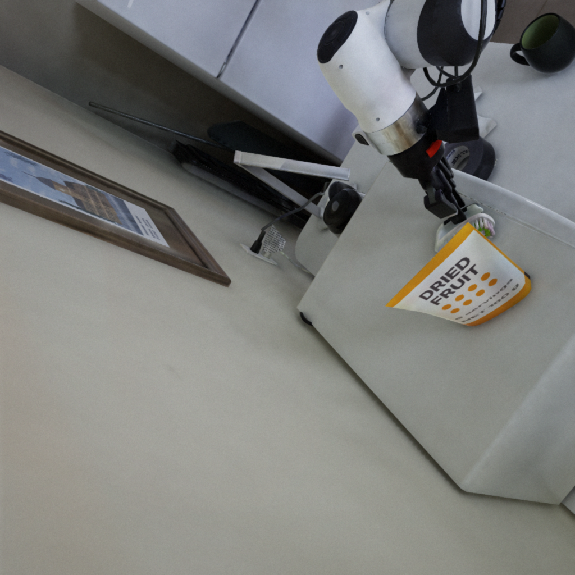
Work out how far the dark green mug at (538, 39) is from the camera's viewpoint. About 116.8 cm
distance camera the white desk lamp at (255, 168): About 146.8 cm
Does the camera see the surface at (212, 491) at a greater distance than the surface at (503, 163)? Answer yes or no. No
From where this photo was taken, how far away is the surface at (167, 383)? About 56.0 cm
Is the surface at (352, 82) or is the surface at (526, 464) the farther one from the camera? The surface at (526, 464)
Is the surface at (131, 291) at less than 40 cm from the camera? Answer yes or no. No
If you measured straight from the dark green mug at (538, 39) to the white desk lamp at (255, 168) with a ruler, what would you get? About 76.1 cm
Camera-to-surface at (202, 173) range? About 248.6 cm
